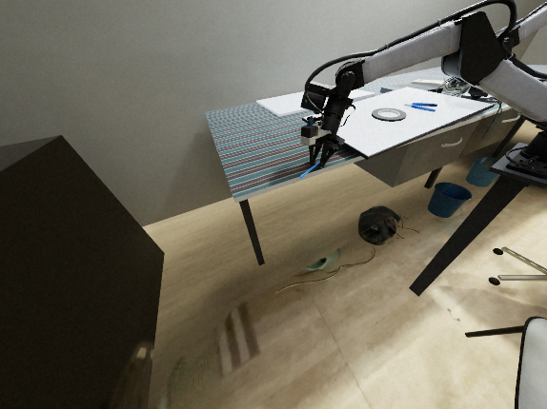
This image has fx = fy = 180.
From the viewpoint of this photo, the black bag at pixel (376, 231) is 1.165 metres away.
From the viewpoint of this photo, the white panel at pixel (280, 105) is 1.153 metres away.
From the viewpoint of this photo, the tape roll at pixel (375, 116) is 0.697 metres away.
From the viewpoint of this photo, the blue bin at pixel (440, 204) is 1.278 metres away.
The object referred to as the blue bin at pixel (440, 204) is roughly 0.260 metres long.
